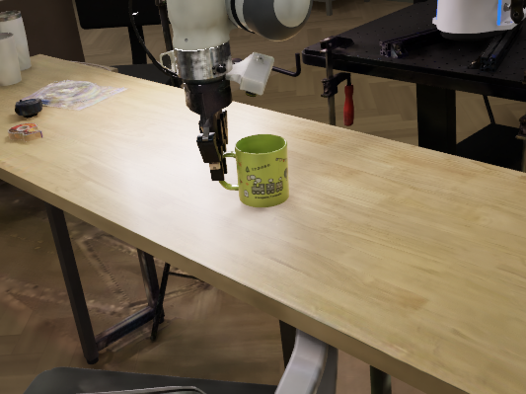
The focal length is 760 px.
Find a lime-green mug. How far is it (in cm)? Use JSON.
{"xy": [254, 167], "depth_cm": 120.2}
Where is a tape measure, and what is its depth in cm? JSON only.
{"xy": [28, 107], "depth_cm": 176.6}
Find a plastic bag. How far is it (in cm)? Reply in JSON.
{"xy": [67, 94], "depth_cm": 185.8}
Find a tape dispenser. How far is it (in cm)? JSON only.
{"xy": [28, 133], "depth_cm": 164.2}
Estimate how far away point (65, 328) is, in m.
2.187
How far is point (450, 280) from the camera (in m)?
0.991
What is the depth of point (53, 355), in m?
2.075
